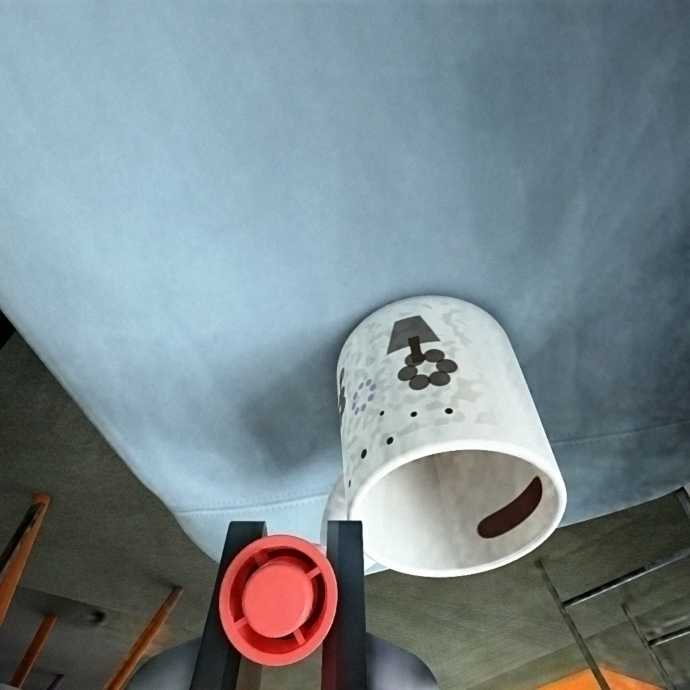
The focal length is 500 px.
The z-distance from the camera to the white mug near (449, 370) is 21.1cm.
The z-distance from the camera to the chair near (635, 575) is 135.9cm.
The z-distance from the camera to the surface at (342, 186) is 22.5cm.
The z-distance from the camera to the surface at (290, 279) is 25.4cm.
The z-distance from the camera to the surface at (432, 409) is 19.5cm.
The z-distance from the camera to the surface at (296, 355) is 28.3cm.
